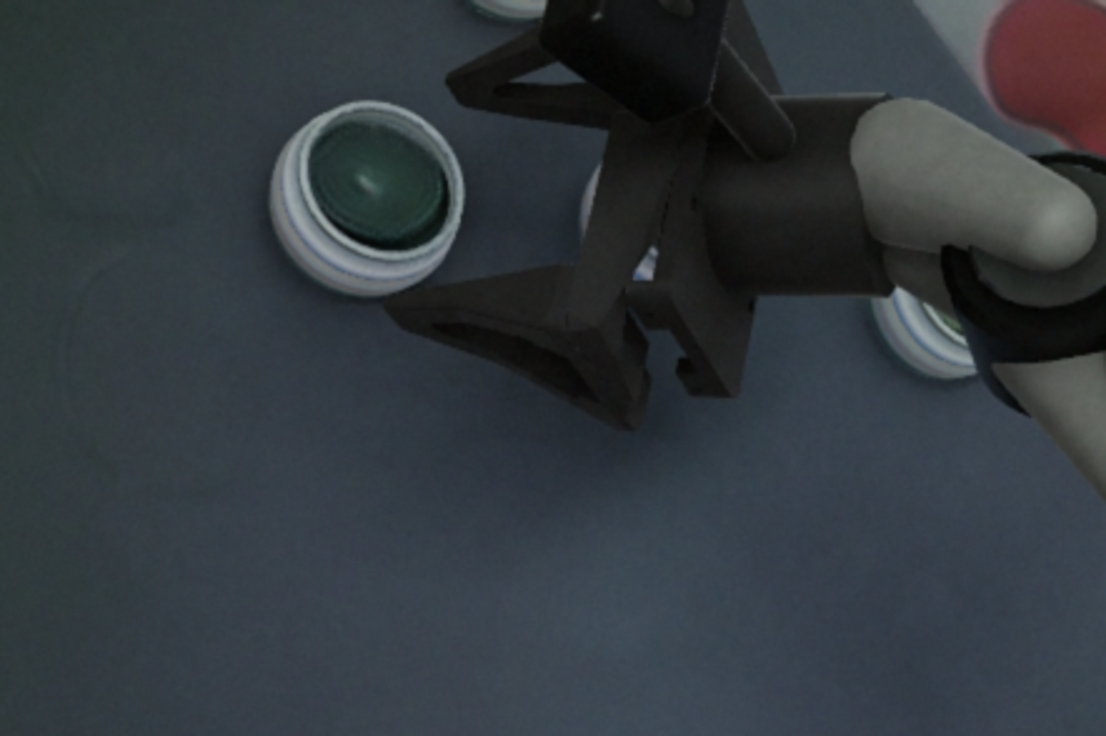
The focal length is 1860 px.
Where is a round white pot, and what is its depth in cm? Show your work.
Pixel: (379, 236)
Edges: (280, 242), (454, 155)
Size in the image = √((454 - 280)² + (242 - 155)²) = 195 px
Actual size ≈ 6.6 cm
Distance from the camera = focal length · actual size / size in the image = 1860 · 6.6 / 195 = 63.0 cm
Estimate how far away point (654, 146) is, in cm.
51.1
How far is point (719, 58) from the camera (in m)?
0.470
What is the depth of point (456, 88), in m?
0.583
